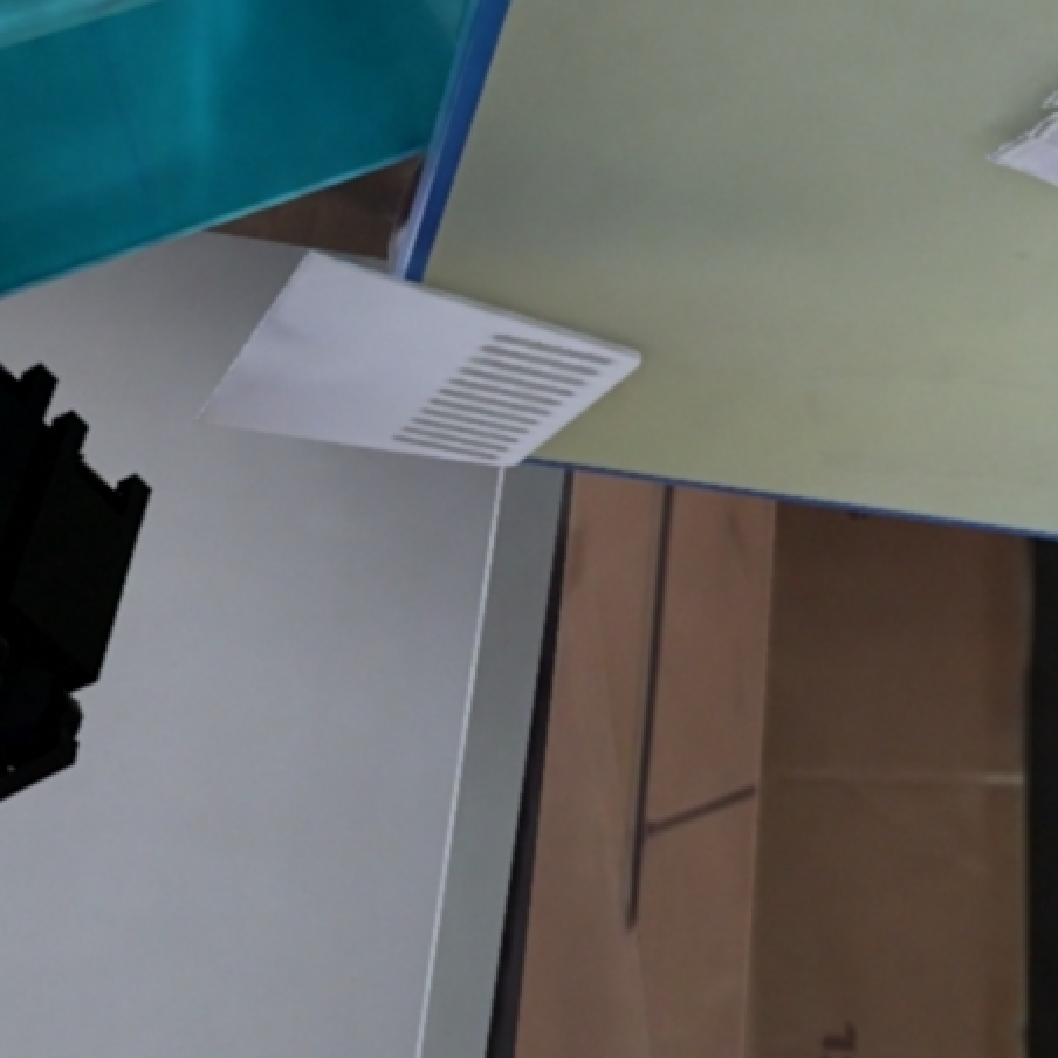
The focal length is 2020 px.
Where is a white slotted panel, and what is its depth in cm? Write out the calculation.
Pixel: (434, 380)
Opposite edges: (250, 337), (608, 390)
Apparent size = sqrt((608 - 250)^2 + (390 - 337)^2) = 362 px
True size ≈ 12.2 cm
Depth = focal length * true size / apparent size = 2020 * 12.2 / 362 = 68.1 cm
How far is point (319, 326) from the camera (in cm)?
66.3
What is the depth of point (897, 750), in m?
0.924
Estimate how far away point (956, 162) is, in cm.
52.9
